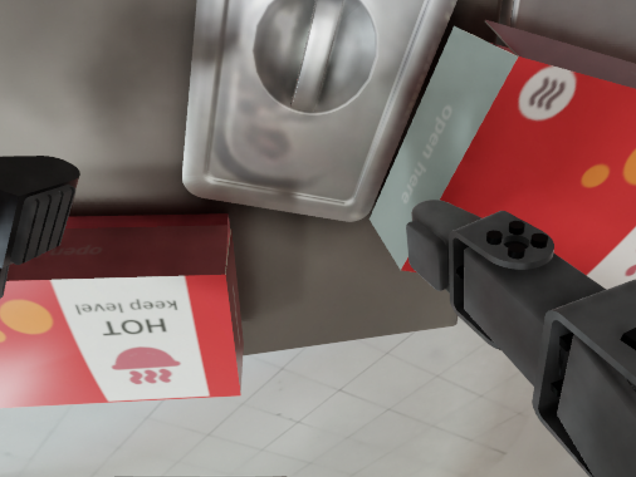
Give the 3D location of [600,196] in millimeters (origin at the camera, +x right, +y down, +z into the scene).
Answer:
(123, -19, 180)

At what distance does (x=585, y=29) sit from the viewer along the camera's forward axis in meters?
0.195

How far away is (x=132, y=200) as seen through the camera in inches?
9.07

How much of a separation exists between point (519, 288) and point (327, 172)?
14.0 centimetres

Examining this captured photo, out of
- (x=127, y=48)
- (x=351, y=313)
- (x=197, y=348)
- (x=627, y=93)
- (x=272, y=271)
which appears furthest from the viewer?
(x=351, y=313)

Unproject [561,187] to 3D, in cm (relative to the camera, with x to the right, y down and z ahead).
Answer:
(10.3, -2.2, 17.6)

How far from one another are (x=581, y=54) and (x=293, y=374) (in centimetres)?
167.1

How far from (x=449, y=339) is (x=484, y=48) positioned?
1629 mm

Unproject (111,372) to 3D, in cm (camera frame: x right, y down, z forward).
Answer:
(-11.7, 7.5, 23.0)

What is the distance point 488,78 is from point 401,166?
0.060 m

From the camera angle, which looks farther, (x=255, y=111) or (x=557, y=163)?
(x=255, y=111)

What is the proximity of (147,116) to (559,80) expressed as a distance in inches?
7.13

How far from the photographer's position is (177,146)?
0.212 m

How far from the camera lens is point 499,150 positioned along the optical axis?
0.533 feet

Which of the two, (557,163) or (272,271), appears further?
(272,271)

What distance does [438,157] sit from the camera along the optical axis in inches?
6.97

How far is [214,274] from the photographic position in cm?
19.5

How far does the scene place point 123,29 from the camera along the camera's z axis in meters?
0.175

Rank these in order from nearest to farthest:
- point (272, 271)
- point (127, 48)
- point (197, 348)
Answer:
1. point (127, 48)
2. point (197, 348)
3. point (272, 271)

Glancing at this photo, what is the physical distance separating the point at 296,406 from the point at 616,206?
6.042 ft

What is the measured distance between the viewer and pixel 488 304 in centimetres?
11.1

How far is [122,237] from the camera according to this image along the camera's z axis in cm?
21.2

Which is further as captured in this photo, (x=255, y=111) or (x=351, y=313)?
(x=351, y=313)
